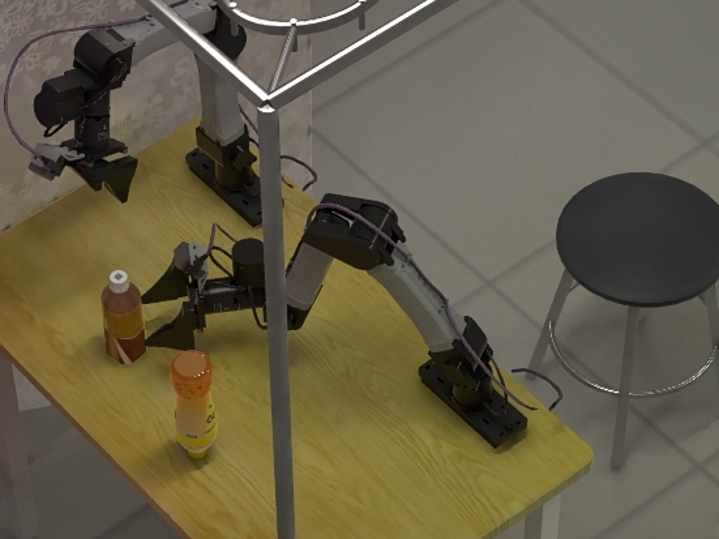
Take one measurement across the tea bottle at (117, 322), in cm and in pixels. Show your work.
Real span ≈ 6.6 cm
Opposite edges: (103, 324), (143, 321)
Span in pixels = √((143 - 103)² + (324 - 321)²) = 40 px
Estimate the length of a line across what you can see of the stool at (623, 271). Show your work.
Real span ≈ 53.4 cm
Opposite edges: (623, 173), (623, 453)
Span in pixels = 453 - 173 = 280 px
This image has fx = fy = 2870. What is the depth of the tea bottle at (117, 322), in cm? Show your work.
Distance from the camera = focal length · real span / span in pixels = 2870 · 6.6 / 40 = 473.6 cm
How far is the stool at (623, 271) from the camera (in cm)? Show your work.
Distance from the camera = focal length · real span / span in pixels = 2870 · 53.4 / 280 = 547.4 cm
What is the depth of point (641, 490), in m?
5.43
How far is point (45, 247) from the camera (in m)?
4.90
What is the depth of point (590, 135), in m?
6.02
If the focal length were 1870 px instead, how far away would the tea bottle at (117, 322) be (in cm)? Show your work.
Distance from the camera = focal length · real span / span in pixels = 1870 · 6.6 / 40 = 308.6 cm
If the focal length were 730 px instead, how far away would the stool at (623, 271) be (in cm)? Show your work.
Distance from the camera = focal length · real span / span in pixels = 730 · 53.4 / 280 = 139.2 cm
